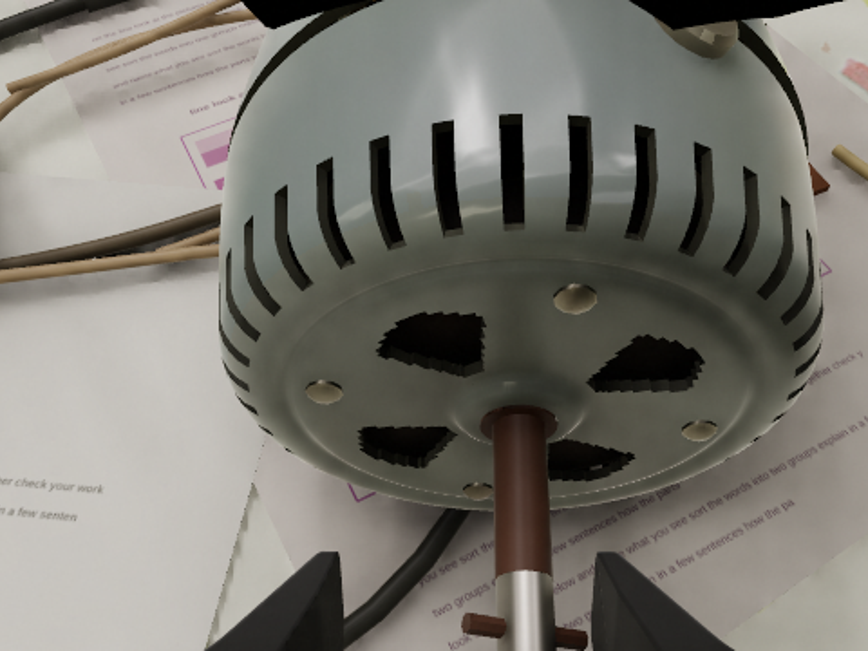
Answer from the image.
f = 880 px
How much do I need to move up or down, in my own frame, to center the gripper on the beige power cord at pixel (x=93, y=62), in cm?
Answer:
Up by 5 cm.
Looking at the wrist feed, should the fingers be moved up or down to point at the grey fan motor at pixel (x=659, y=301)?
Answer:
Up.
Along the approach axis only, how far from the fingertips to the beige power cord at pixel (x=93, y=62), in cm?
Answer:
Approximately 15 cm.
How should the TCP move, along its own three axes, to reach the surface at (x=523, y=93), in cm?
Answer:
Right by 1 cm, up by 7 cm, forward by 1 cm.
